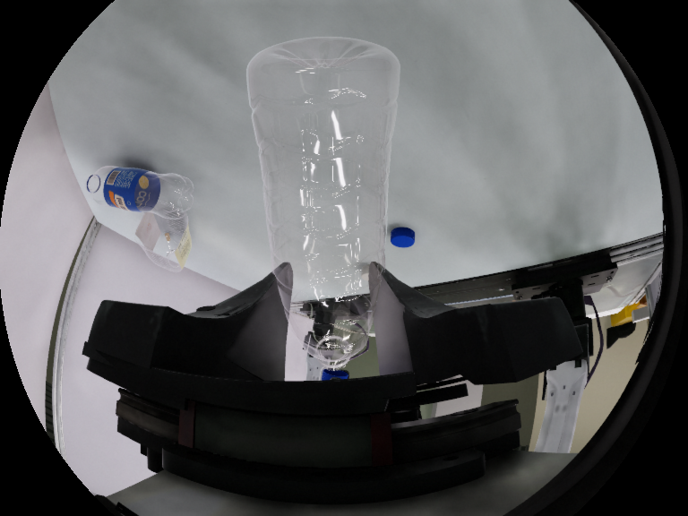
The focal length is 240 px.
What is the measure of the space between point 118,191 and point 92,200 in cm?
35.0

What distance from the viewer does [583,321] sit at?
21.3 cm

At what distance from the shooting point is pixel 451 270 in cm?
36.0

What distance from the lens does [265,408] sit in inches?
1.01

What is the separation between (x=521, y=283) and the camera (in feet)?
1.01

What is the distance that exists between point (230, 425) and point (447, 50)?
18.0 centimetres

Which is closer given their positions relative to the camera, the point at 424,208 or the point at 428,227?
the point at 424,208

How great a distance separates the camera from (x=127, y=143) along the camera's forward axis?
7.31 inches

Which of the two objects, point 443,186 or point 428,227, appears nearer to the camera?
point 443,186

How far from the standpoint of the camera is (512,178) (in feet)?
0.56

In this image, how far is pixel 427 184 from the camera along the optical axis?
0.20m

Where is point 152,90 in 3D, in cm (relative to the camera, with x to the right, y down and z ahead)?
(-17.4, -15.3, 12.7)

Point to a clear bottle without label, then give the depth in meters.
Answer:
(319,138), 0.065 meters

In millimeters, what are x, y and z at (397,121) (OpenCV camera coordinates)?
(39, -101, 153)

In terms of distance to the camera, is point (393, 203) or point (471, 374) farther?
point (393, 203)

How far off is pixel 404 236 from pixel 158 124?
12.05 inches

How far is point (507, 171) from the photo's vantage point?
0.540 feet

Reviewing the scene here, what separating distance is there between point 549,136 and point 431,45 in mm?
115
